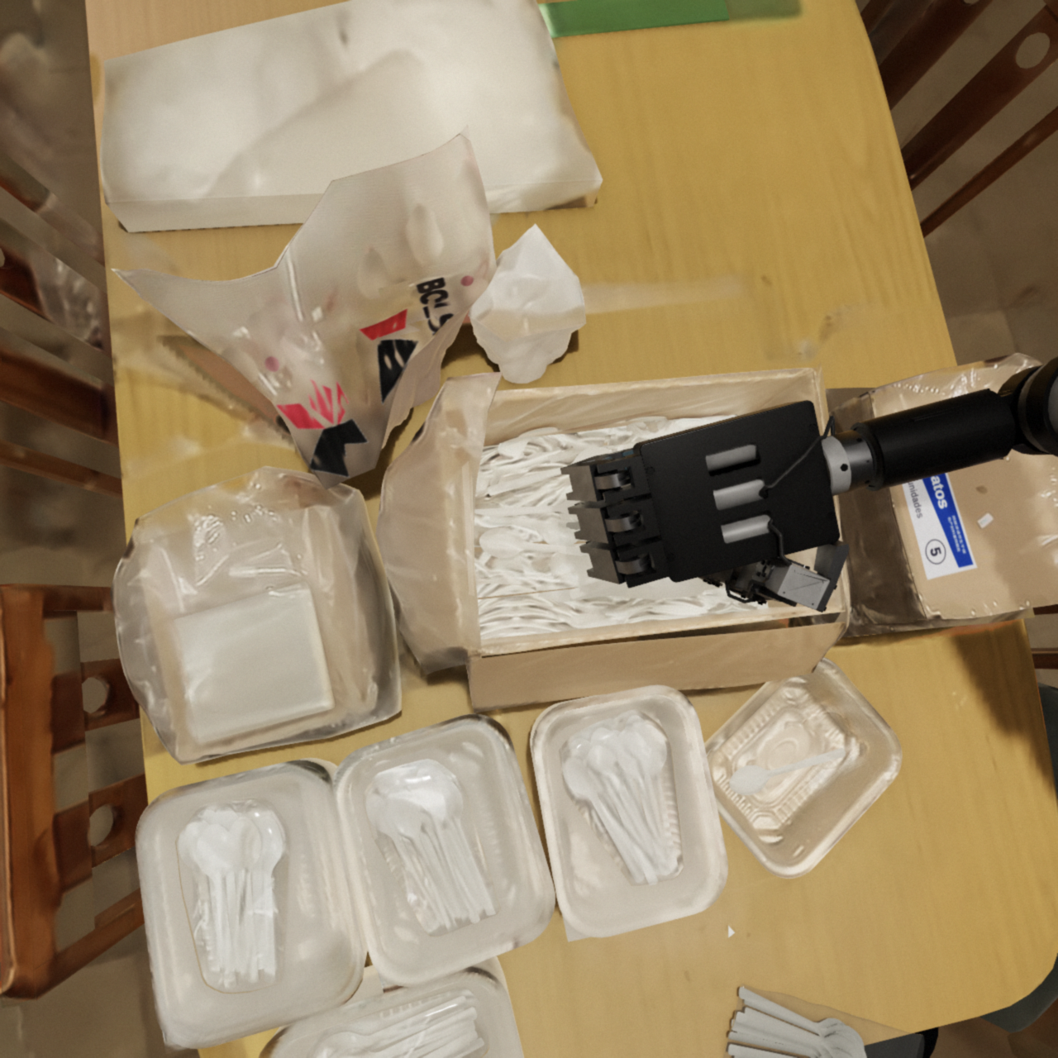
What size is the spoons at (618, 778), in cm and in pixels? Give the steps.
Real size ≈ 14.0 cm
Opposite edges: (611, 716), (632, 886)
Size in pixels = √((632 − 611)² + (886 − 716)²) = 171 px
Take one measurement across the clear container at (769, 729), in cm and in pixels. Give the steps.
Real size ≈ 18.2 cm
Opposite edges: (732, 830), (867, 700)
Size in pixels = √((867 − 732)² + (830 − 700)²) = 187 px
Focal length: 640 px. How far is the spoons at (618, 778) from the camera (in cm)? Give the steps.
Distance = focal length × real size / size in pixels = 640 × 14.0 / 171 = 52.4 cm
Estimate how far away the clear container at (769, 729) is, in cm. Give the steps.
Distance = focal length × real size / size in pixels = 640 × 18.2 / 187 = 62.3 cm
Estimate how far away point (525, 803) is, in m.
0.531
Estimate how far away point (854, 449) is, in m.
0.438
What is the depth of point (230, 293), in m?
0.492
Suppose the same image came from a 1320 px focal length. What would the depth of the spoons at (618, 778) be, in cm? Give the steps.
Distance = focal length × real size / size in pixels = 1320 × 14.0 / 171 = 108.1 cm
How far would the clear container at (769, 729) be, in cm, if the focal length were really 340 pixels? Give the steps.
Distance = focal length × real size / size in pixels = 340 × 18.2 / 187 = 33.1 cm
